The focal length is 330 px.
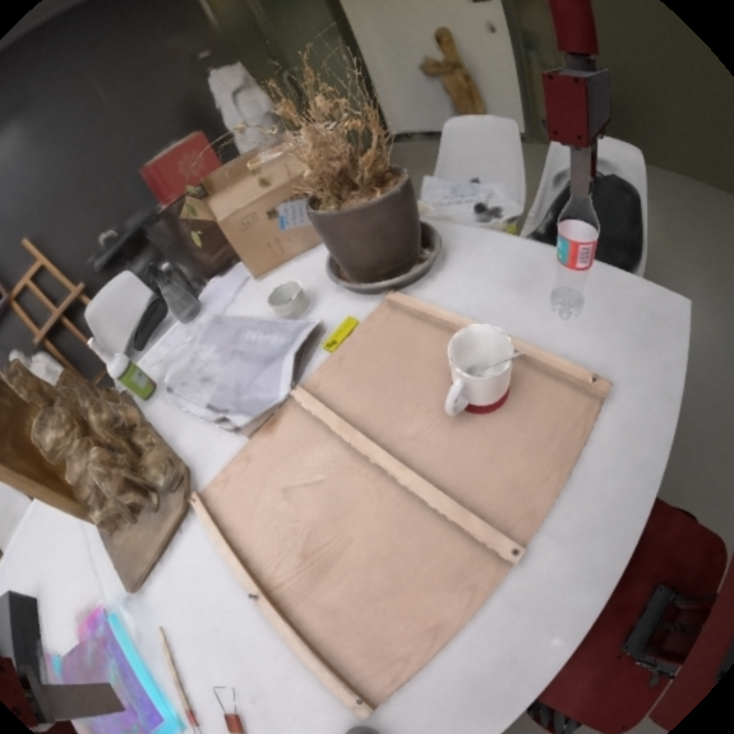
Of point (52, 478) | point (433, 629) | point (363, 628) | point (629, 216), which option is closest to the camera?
point (433, 629)

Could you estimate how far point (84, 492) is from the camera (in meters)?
0.425

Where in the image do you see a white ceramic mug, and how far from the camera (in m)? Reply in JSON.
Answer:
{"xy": [488, 387], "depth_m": 0.404}

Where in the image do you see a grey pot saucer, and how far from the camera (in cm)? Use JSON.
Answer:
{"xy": [426, 249], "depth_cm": 69.8}

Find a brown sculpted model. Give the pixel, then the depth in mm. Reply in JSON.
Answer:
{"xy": [106, 488], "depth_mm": 412}

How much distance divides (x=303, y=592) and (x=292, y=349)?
416mm

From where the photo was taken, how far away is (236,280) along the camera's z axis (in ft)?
2.974

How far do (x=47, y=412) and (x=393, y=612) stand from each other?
0.691 m

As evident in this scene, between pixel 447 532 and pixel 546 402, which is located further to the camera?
pixel 546 402

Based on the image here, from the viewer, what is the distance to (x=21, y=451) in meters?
0.363

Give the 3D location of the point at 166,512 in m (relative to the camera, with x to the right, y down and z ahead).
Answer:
(-0.354, 0.260, 0.476)

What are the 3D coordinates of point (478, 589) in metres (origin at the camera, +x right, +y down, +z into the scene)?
(0.136, 0.264, 0.320)

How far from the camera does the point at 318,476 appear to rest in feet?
1.549

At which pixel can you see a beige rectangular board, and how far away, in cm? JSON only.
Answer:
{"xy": [346, 573], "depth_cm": 37.5}

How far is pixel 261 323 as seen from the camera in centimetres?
70.4

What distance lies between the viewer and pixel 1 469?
11.02 inches

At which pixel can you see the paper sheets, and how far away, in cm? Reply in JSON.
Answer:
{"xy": [262, 373], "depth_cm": 61.2}

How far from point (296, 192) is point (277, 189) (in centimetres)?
4.9

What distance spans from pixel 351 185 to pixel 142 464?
0.668 meters

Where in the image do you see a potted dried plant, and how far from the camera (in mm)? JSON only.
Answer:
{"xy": [363, 211], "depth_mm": 534}

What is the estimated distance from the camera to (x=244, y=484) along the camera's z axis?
497 mm

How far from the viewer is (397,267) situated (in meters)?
0.657

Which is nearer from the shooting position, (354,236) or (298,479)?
(298,479)
